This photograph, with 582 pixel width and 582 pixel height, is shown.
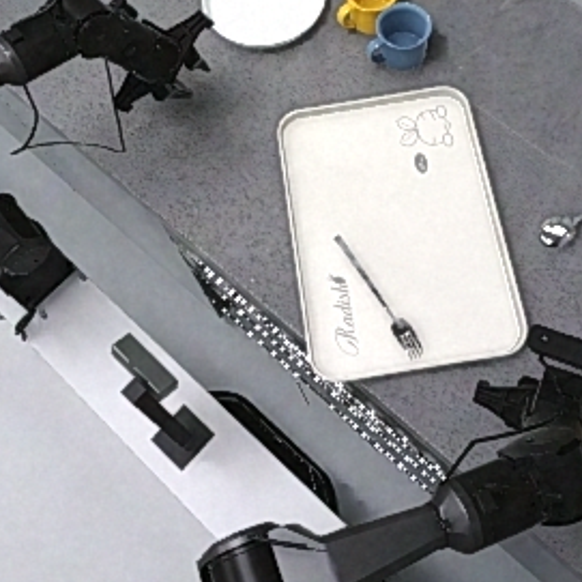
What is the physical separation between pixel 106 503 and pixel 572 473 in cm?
62.8

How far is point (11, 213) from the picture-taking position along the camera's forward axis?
3.574 ft

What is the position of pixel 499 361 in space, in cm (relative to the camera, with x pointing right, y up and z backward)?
(24.7, -8.1, -102.4)

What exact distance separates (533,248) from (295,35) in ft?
1.439

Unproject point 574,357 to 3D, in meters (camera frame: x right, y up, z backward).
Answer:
(0.264, -0.060, -0.803)

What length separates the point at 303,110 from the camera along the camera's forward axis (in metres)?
1.134

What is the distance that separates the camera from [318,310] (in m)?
1.063

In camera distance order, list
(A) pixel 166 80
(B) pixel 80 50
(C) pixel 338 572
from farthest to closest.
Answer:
(A) pixel 166 80, (B) pixel 80 50, (C) pixel 338 572

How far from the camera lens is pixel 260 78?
117.5 cm

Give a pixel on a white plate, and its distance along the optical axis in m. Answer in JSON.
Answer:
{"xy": [269, 9], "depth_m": 1.206}

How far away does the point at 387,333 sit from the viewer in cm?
104.5

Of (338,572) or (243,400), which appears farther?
(243,400)

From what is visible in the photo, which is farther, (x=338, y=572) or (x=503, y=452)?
(x=503, y=452)

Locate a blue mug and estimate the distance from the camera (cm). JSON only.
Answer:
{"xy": [400, 41], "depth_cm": 116.7}

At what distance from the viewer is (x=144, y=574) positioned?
1.085 metres

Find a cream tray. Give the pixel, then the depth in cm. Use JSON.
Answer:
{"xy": [460, 278], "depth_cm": 105.7}

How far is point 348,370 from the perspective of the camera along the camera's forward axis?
40.82 inches

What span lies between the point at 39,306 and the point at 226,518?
1.278 ft

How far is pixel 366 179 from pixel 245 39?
283 millimetres

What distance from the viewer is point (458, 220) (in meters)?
1.080
